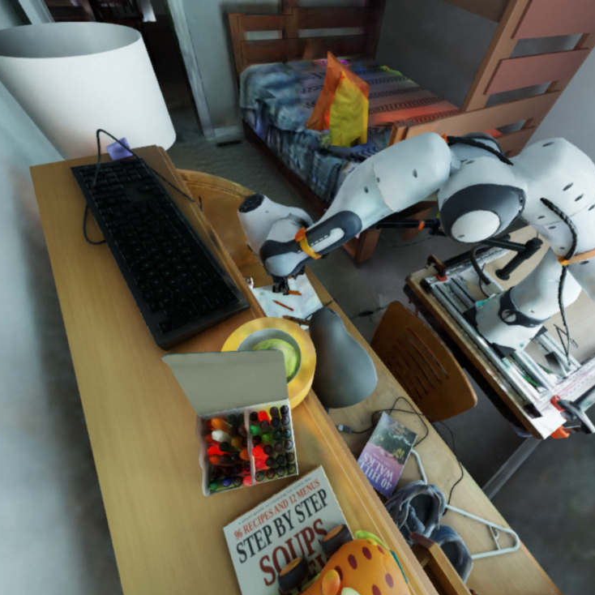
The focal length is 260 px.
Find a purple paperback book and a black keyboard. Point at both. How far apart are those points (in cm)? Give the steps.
Purple paperback book: at (384, 468), depth ≈ 64.8 cm
Black keyboard: at (130, 211), depth ≈ 44.6 cm
Gap across the image ≈ 73.7 cm
Depth gap = 64.8 − 44.6 = 20.2 cm
Straight-line distance = √(gap across the image² + depth gap²) = √(73.7² + 20.2²) = 76.4 cm
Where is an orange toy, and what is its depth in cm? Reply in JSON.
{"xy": [352, 566], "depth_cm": 20.3}
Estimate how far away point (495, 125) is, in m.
1.64
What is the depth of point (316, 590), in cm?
20.0
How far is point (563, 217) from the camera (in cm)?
41.7
